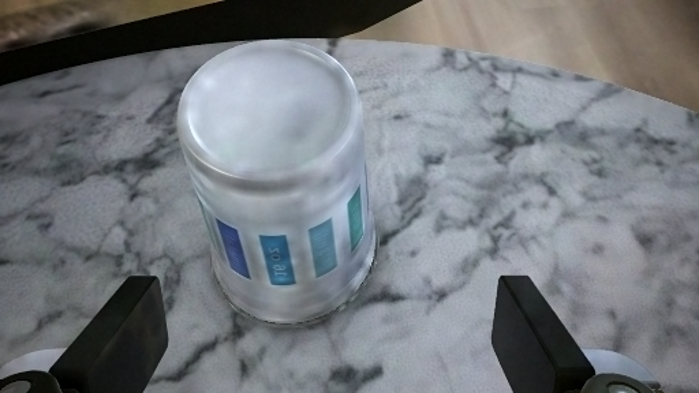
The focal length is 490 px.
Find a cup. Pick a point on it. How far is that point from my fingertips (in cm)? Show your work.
Where the fingertips would meet: pixel (332, 284), depth ≈ 13.9 cm
Cup: pixel (286, 229), depth ≈ 18.5 cm
Forward = object depth - fingertip depth = 18.5 - 13.9 = 4.6 cm
Right of the fingertips ≈ -1.9 cm
Down from the fingertips ≈ -1.2 cm
Distance = √(forward² + right² + down²) = √(4.6² + (-1.9)² + (-1.2)²) = 5.1 cm
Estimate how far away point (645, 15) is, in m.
1.482
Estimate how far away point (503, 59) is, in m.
0.358
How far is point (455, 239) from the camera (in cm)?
28.7
